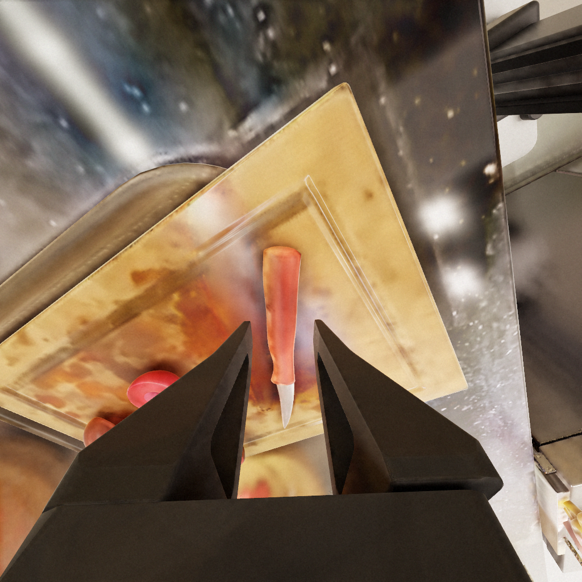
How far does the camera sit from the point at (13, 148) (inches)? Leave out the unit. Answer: 4.7
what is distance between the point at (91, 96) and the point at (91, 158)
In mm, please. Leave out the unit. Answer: 26
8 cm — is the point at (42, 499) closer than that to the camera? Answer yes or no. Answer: No
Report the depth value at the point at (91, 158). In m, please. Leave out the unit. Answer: 0.123
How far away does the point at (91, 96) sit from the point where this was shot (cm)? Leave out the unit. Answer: 11.1
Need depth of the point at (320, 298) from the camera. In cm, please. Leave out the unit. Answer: 12.8
